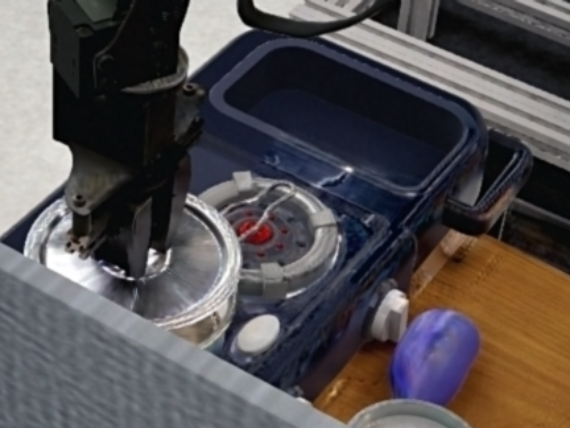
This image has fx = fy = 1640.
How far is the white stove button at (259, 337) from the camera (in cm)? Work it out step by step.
Actual size ≈ 1.7 cm
Endpoints: (246, 324), (269, 347)
Size in pixels = √((269 − 246)² + (347 − 324)²) = 33 px
Depth = focal length × actual size / size in pixels = 1640 × 1.7 / 33 = 84.5 cm
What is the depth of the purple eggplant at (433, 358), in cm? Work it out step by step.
Actual size ≈ 3.8 cm
Endpoints: (399, 340), (465, 376)
Size in pixels = √((465 − 399)² + (376 − 340)²) = 75 px
Depth = focal length × actual size / size in pixels = 1640 × 3.8 / 75 = 83.1 cm
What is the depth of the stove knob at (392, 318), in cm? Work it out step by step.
Actual size ≈ 2.8 cm
Endpoints: (383, 341), (402, 293)
Size in pixels = √((402 − 383)² + (341 − 293)²) = 52 px
Depth = focal length × actual size / size in pixels = 1640 × 2.8 / 52 = 88.3 cm
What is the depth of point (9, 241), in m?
0.85
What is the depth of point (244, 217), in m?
0.87
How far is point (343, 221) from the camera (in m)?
0.88
